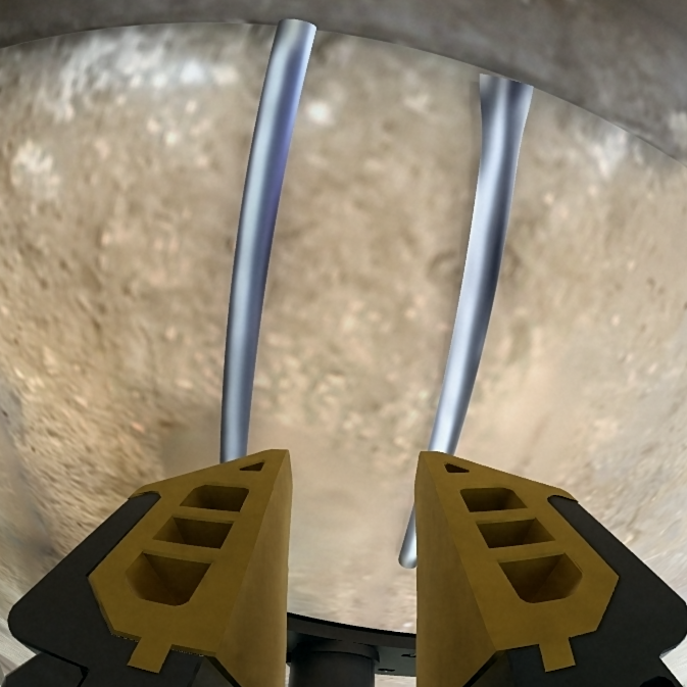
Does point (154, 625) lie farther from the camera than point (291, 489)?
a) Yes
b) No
b) No
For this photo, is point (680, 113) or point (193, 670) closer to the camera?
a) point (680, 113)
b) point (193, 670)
b) point (193, 670)
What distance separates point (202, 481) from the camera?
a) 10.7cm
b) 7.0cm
b) 7.0cm
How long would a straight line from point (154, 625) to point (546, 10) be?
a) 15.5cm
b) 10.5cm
a) 15.5cm
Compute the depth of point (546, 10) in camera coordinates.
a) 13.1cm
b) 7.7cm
b) 7.7cm
